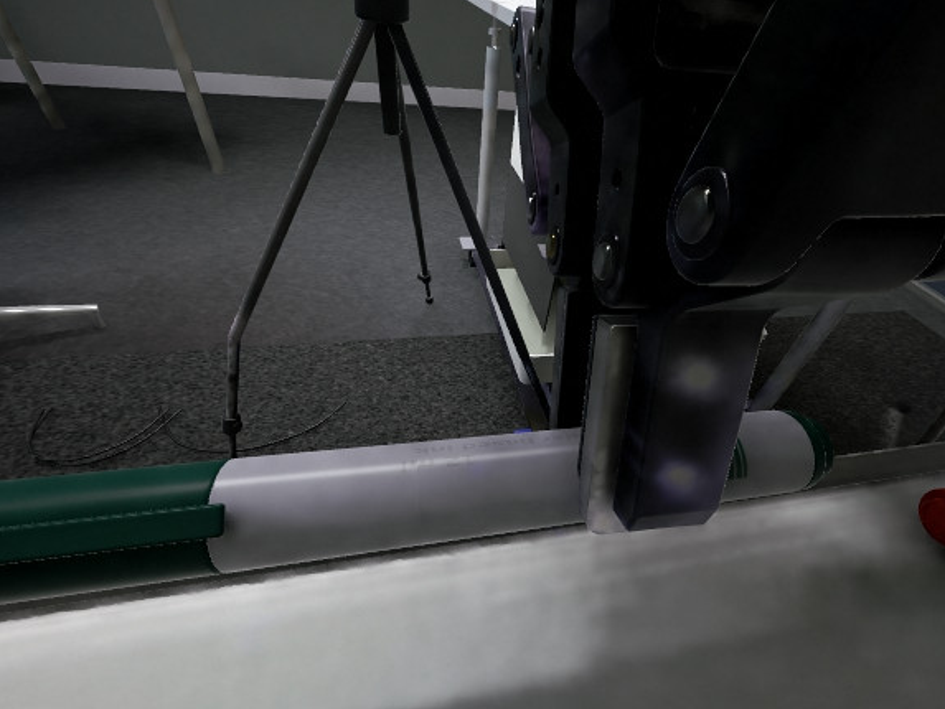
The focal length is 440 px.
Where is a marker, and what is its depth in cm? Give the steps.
Position in the image: (531, 475)
Edge pixels: (224, 516), (577, 466)
Span in pixels = √((577 − 224)² + (516 − 466)²) = 357 px
True span ≈ 5.4 cm
Depth = focal length × true span ÷ span in pixels = 440 × 5.4 ÷ 357 = 6.7 cm
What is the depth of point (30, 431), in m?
0.870
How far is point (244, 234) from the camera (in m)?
1.504
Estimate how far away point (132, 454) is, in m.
0.855
